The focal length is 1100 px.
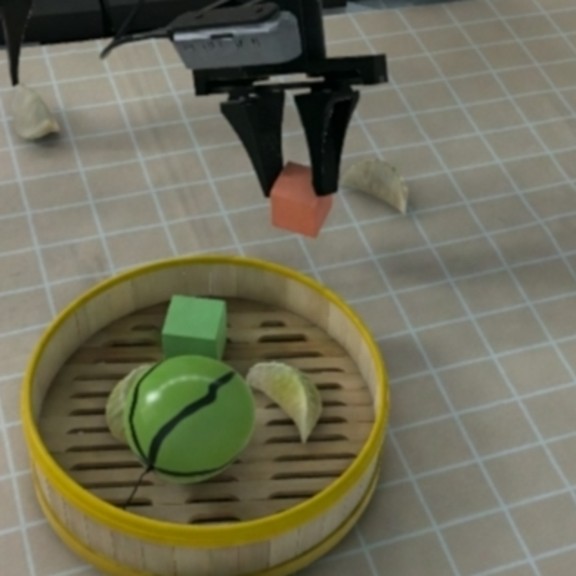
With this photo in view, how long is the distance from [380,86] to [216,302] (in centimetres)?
35.1

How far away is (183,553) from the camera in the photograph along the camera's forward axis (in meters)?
0.610

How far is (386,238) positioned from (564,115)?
23.4cm

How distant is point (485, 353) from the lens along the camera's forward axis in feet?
2.536

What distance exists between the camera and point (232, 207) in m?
0.871

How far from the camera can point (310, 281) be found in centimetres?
72.7

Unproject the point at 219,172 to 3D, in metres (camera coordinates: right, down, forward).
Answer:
(-0.055, -0.093, 0.900)

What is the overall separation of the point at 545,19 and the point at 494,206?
28.5cm

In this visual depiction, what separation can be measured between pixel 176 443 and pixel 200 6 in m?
0.560

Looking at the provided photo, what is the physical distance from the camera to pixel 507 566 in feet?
2.148

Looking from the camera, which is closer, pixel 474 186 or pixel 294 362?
pixel 294 362

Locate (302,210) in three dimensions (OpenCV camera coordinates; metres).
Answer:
(0.010, -0.054, 0.778)

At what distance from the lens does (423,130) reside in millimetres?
946

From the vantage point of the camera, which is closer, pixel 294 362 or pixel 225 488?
pixel 225 488

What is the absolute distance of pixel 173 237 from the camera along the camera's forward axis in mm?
845

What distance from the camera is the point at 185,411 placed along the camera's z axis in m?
0.613

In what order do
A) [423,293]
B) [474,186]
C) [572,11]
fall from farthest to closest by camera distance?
1. [572,11]
2. [474,186]
3. [423,293]
